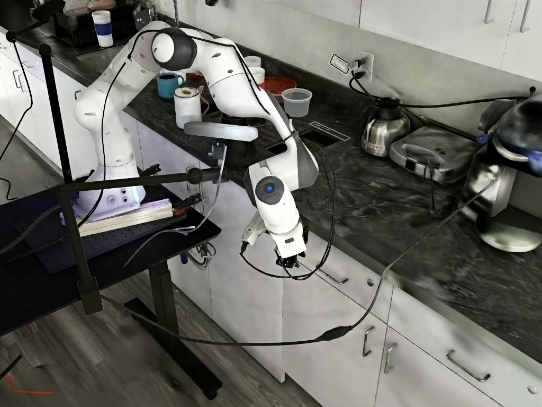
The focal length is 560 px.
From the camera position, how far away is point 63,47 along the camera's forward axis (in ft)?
9.225

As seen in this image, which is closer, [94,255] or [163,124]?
[94,255]

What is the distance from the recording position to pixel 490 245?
1.473m

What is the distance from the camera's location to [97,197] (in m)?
1.662

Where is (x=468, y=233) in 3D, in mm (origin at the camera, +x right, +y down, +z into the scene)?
(538, 83, 1515)

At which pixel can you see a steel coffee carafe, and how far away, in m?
(387,130), 1.801 m

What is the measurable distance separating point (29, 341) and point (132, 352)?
0.445 metres

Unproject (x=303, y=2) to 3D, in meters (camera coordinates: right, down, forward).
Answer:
(0.098, -0.605, 1.678)

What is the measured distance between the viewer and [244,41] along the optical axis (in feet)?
8.239

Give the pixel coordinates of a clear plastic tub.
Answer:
[296, 106]

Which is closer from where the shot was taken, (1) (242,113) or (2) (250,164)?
(1) (242,113)

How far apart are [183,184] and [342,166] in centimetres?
64.7

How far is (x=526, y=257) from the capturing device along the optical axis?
4.700ft

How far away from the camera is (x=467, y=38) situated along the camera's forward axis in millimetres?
1319

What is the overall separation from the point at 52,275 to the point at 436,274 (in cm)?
103.9

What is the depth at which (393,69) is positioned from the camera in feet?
6.354

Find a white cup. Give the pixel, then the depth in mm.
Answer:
(106, 29), 2770 mm

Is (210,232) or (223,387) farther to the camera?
(223,387)

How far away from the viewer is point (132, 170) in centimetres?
170.2

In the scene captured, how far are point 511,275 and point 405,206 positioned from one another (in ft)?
1.191
